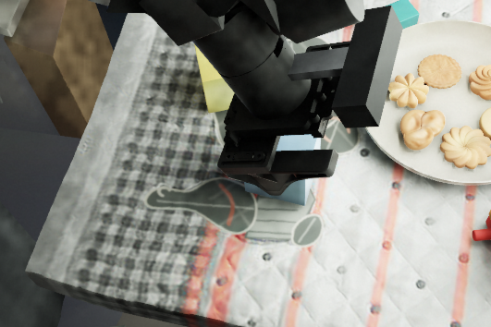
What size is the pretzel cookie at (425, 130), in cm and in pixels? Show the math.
True size ≈ 3.9 cm
Endpoints: (400, 130), (441, 130)
Apparent size = 441 − 400 = 41 px
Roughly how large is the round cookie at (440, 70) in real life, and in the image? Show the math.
True size ≈ 4.4 cm
Endpoints: (418, 67), (461, 74)
Apparent size = √((461 − 418)² + (74 − 67)²) = 44 px
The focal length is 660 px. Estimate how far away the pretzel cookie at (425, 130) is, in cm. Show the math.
Depth = focal length × true size / apparent size = 660 × 3.9 / 41 = 62.8 cm
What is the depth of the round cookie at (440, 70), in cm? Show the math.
Depth = focal length × true size / apparent size = 660 × 4.4 / 44 = 66.0 cm
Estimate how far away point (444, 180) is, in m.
0.610
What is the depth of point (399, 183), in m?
0.642
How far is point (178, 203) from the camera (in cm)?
66.3
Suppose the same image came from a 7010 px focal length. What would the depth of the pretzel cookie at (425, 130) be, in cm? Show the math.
Depth = focal length × true size / apparent size = 7010 × 3.9 / 41 = 666.8 cm
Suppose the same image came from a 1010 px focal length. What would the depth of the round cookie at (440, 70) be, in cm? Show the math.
Depth = focal length × true size / apparent size = 1010 × 4.4 / 44 = 101.0 cm
